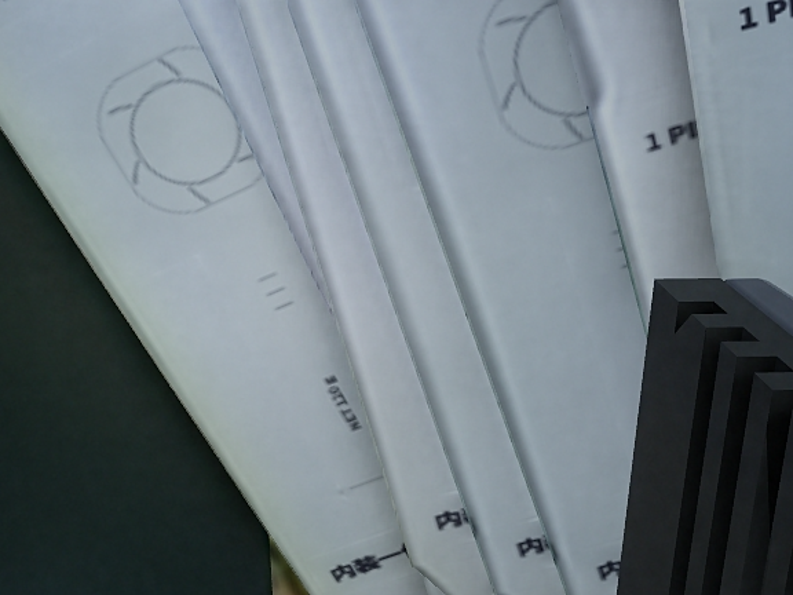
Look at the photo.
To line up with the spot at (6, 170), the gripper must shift left.
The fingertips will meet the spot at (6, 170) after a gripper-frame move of 47 mm left, 17 mm down and 151 mm forward.
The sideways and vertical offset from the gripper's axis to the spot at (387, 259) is 26 mm right and 29 mm down.
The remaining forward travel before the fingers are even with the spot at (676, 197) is 122 mm.
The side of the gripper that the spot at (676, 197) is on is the right.
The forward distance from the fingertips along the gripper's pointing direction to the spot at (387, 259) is 132 mm.
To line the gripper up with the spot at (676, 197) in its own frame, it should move 75 mm right and 15 mm down.
